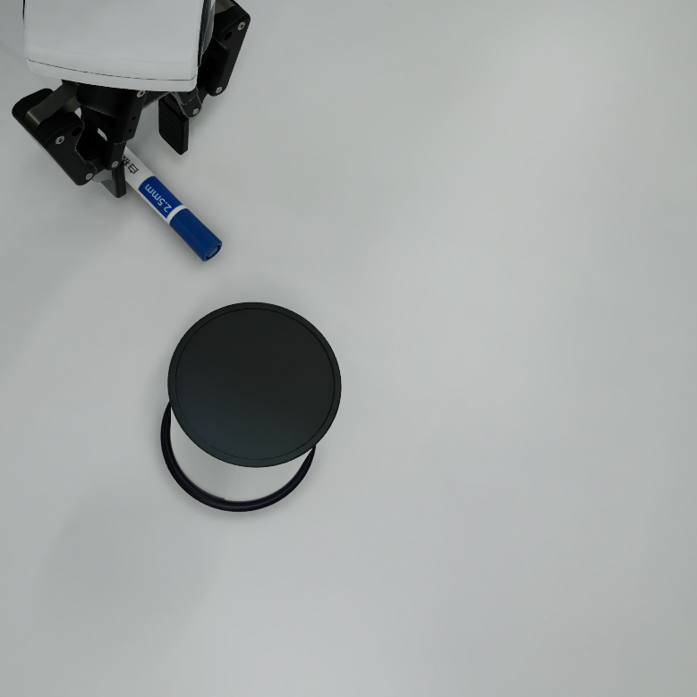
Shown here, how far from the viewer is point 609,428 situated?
0.54m

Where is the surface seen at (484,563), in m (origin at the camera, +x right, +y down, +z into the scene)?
(0.081, 0.127, 0.490)

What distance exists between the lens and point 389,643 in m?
0.46

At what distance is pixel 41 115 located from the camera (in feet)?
1.30

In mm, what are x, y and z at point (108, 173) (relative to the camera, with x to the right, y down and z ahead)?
(-139, -102, 471)

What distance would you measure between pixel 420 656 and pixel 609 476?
0.549 feet

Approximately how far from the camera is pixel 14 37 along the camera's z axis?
1.816ft

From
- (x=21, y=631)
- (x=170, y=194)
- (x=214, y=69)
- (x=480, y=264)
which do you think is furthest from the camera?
(x=480, y=264)

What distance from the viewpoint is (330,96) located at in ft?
1.93

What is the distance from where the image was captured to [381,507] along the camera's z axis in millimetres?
489

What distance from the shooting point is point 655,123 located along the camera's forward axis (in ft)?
2.11

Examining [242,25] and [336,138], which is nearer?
[242,25]

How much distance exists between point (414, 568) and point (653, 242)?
30.3cm

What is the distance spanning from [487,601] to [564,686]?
0.06 metres

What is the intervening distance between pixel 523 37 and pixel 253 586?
468 mm

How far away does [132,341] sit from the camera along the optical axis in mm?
494

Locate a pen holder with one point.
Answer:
(242, 377)

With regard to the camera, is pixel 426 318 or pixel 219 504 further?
pixel 426 318
